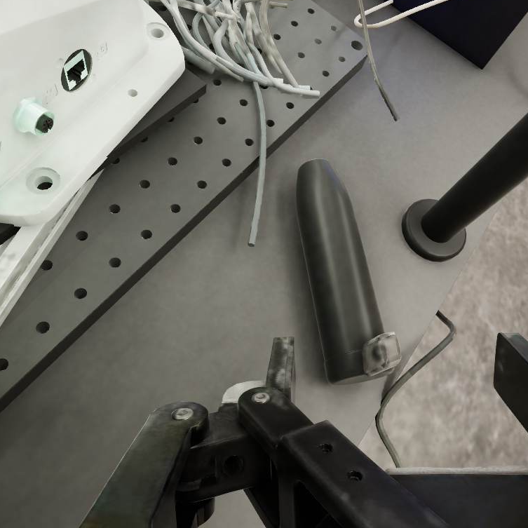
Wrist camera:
1. distance left right from fingers to pixel x=496, y=205 (centimeters)? Round it. Use a full sentence.
With respect to the gripper tips, the lateral displacement of pixel x=496, y=205 is 13 cm to the right.
2. Tell me if the tool tip is pointed at pixel x=414, y=295 with no more than 3 cm of miss.
no
3. How far is the black cylinder located at x=362, y=330 from the end effector fingertips (centimeters)? Round it. Use a full sentence.
From the fingertips, the distance to the black cylinder located at x=362, y=330 comes to 9 cm.
4. Range to pixel x=496, y=205 (centimeters)? Round it. Tell me briefly.
Pixel x=496, y=205 has a depth from the camera of 39 cm.
